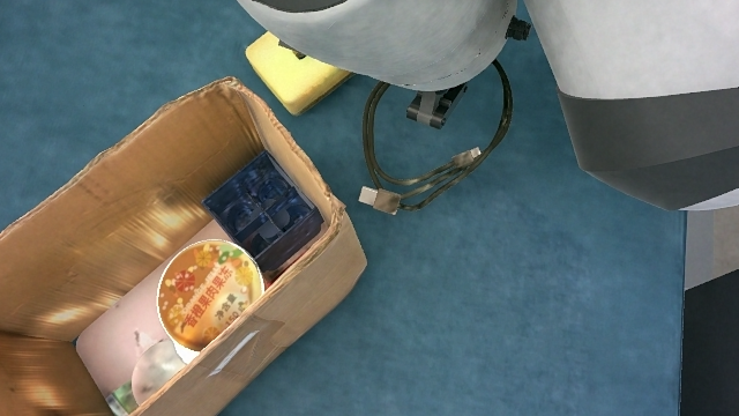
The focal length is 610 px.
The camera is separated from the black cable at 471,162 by 46.5 centimeters.
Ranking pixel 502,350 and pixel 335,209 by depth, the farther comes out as pixel 502,350.
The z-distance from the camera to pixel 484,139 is 52.5 centimeters.
